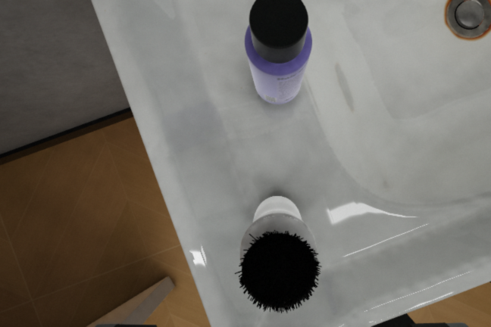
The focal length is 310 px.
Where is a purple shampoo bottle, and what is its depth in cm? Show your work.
Pixel: (274, 79)
Endpoints: (249, 64), (306, 65)
Span in pixels = √((306 − 249)² + (65 − 64)²) = 57 px
Physical span ≈ 3.5 cm
Distance = focal length × physical span / span in pixels = 310 × 3.5 / 57 = 19.0 cm
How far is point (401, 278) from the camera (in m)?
0.26
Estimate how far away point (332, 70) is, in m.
0.34
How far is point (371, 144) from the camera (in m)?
0.34
